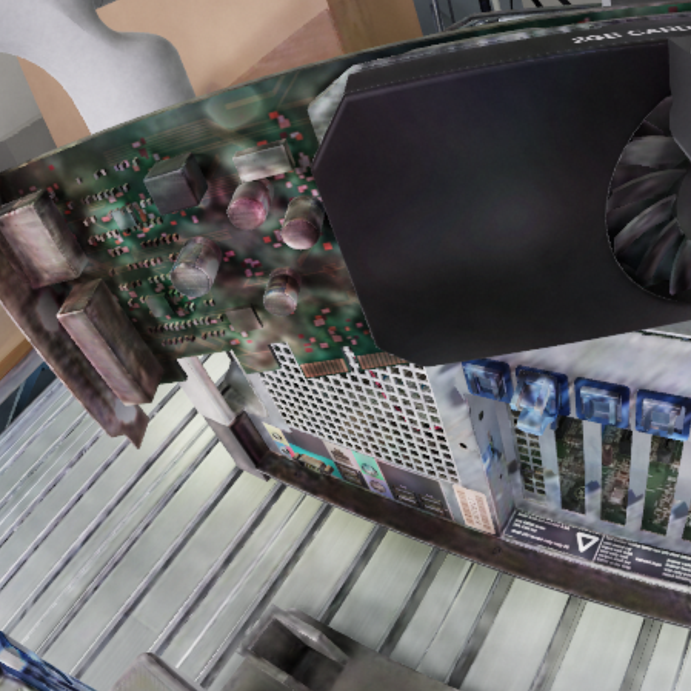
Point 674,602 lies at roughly 0.214 m from the camera.
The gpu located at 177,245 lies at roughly 0.107 m from the camera.
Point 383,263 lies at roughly 0.089 m from the camera.
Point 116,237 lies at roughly 0.107 m from the camera.
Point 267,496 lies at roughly 0.372 m from the camera.
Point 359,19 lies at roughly 1.215 m from the camera.
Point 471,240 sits 0.085 m from the camera.
